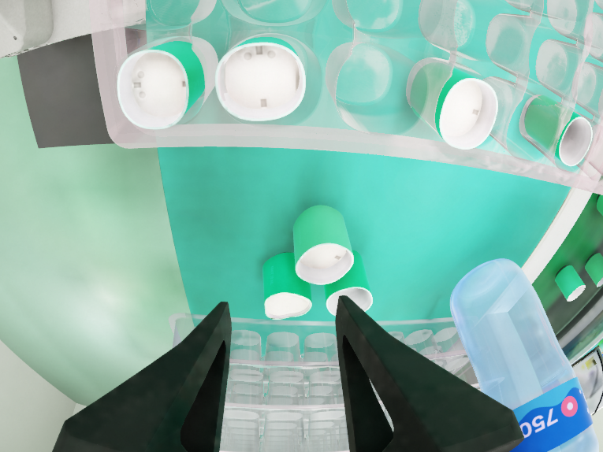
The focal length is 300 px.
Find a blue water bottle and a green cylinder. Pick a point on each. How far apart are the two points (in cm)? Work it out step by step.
Blue water bottle: pixel (511, 331), depth ≈ 14.7 cm
Green cylinder: pixel (329, 240), depth ≈ 14.2 cm
Offset in the image plane ≈ 14.7 cm
Depth offset = 14.7 − 14.2 = 0.5 cm
Total distance = √(offset in the image plane² + depth offset²) = √(14.7² + 0.5²) = 14.7 cm
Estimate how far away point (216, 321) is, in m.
0.09
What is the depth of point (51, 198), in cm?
107.5
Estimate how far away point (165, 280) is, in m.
1.39
